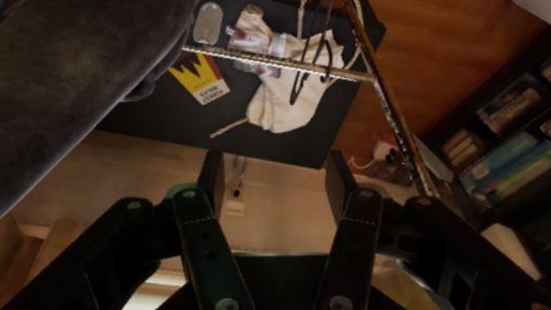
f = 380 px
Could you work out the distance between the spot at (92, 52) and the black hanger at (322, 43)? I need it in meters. 0.529
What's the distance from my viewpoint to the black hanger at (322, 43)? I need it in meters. 0.728
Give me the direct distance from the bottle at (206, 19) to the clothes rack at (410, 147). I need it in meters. 0.590
